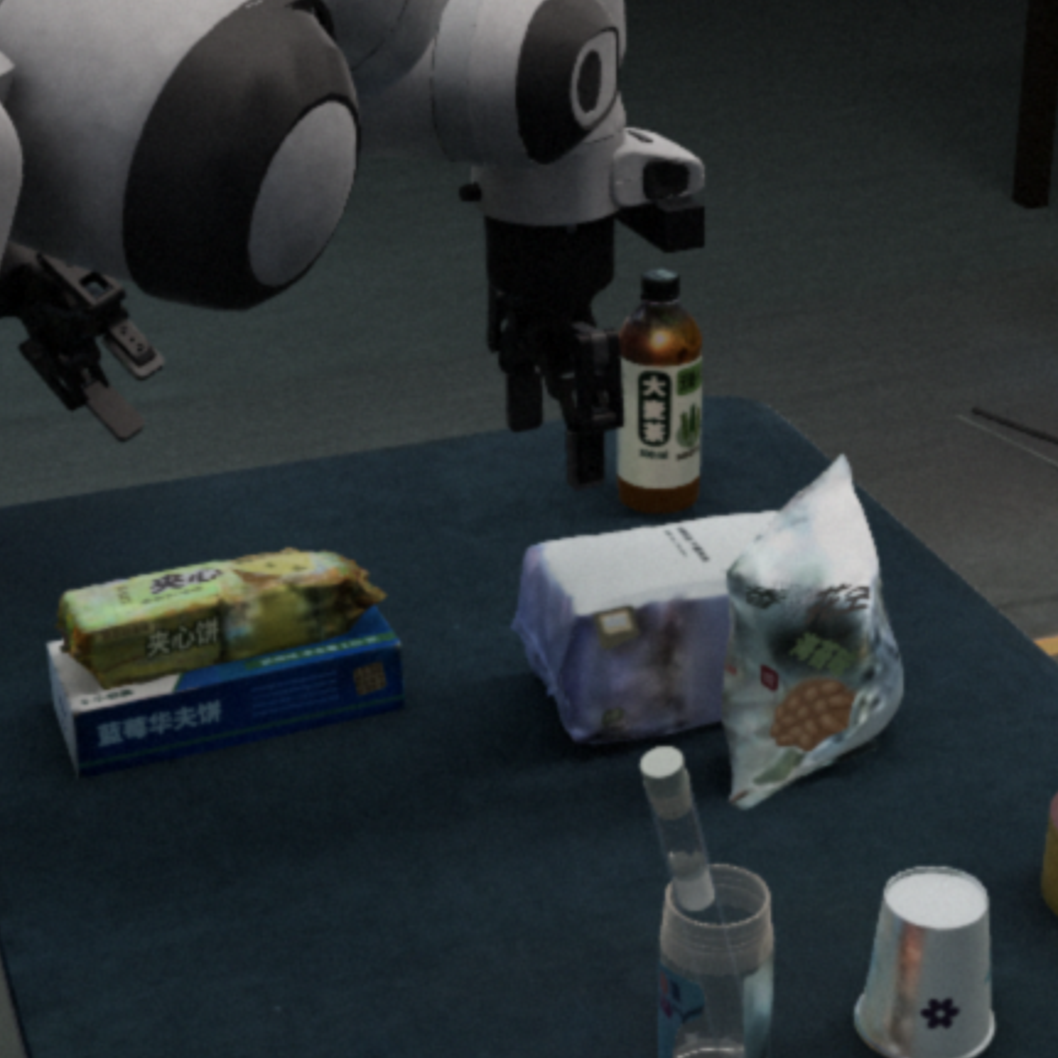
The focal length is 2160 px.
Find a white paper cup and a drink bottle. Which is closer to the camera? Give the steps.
White paper cup: pixel (943, 938), depth: about 110.1 cm
Drink bottle: pixel (664, 347), depth: about 163.6 cm
Comparison: 110.1 < 163.6
Closer to the camera: white paper cup
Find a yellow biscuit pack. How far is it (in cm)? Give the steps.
Location: (214, 622)
Edges: (59, 646), (368, 578)
Apparent size = sqrt((368 - 59)^2 + (646 - 578)^2) = 316 px
True size: about 19.9 cm
Depth = focal length * true size / apparent size = 2160 * 19.9 / 316 = 136.0 cm
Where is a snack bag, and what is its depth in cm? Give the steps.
Location: (830, 627)
Edges: (729, 638), (888, 623)
Apparent size = sqrt((888 - 729)^2 + (638 - 623)^2) = 160 px
True size: about 10.4 cm
Depth = focal length * true size / apparent size = 2160 * 10.4 / 160 = 140.4 cm
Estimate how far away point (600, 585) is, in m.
1.37
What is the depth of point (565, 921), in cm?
123.4
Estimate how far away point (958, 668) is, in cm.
149.7
